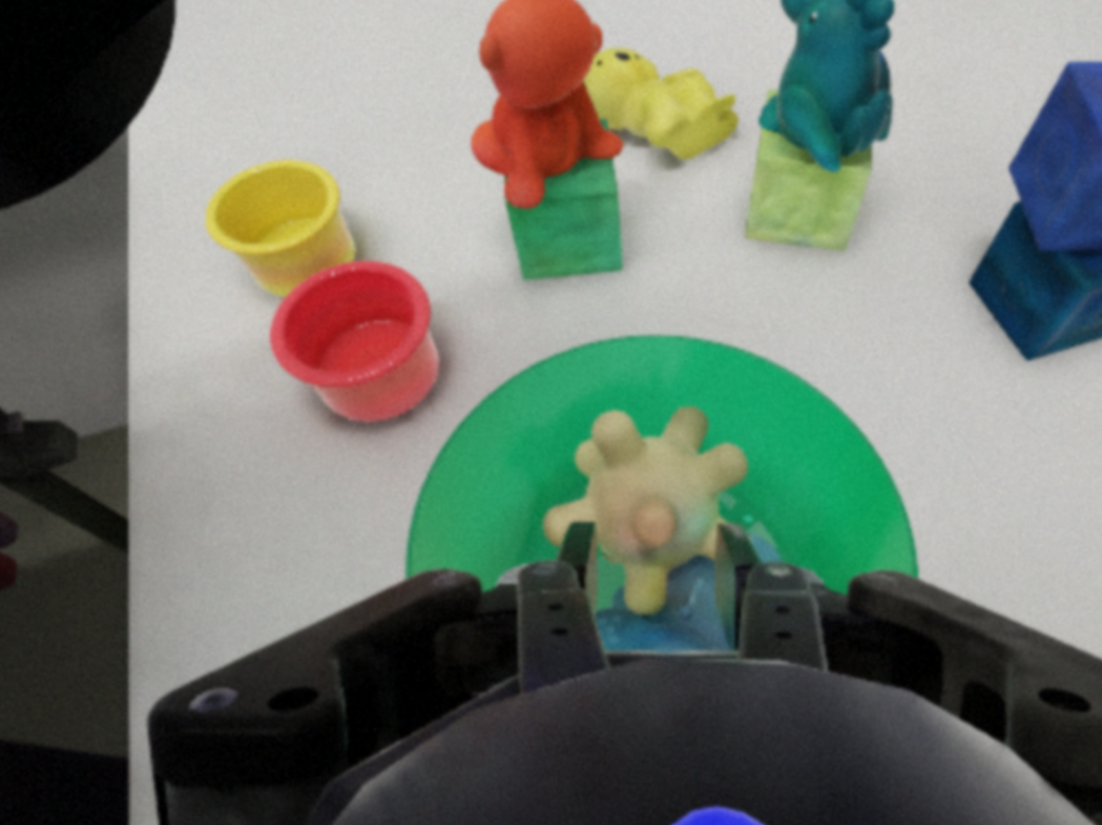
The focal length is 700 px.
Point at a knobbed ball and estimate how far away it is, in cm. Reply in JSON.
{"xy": [669, 518], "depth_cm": 21.8}
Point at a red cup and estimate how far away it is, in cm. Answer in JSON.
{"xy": [379, 374], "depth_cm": 29.2}
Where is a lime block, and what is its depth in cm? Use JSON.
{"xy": [791, 200], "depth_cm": 35.5}
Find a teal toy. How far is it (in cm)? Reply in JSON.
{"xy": [855, 102], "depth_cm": 31.4}
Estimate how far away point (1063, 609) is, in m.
0.282
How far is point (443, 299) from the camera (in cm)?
36.6
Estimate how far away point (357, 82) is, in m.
0.458
